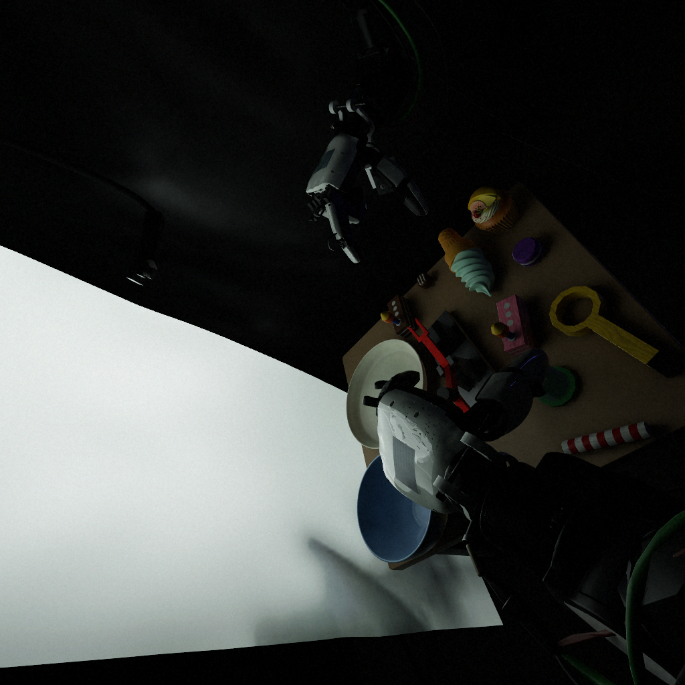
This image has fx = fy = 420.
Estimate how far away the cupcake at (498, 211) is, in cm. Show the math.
Real span ≈ 7.8 cm
Edge pixels: (469, 202), (517, 217)
Span in pixels = √((517 - 469)² + (217 - 202)²) = 50 px
Depth = focal length × real span / span in pixels = 420 × 7.8 / 50 = 65.5 cm
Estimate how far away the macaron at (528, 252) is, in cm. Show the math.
Real span ≈ 4.0 cm
Edge pixels: (517, 243), (538, 260)
Span in pixels = √((538 - 517)² + (260 - 243)²) = 27 px
Depth = focal length × real span / span in pixels = 420 × 4.0 / 27 = 62.2 cm
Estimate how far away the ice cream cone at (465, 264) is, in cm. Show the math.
Real span ≈ 5.5 cm
Edge pixels: (455, 273), (481, 250)
Span in pixels = √((481 - 455)² + (273 - 250)²) = 35 px
Depth = focal length × real span / span in pixels = 420 × 5.5 / 35 = 66.0 cm
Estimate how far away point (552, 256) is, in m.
0.584
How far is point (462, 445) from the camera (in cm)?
30.2
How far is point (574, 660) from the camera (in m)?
0.226
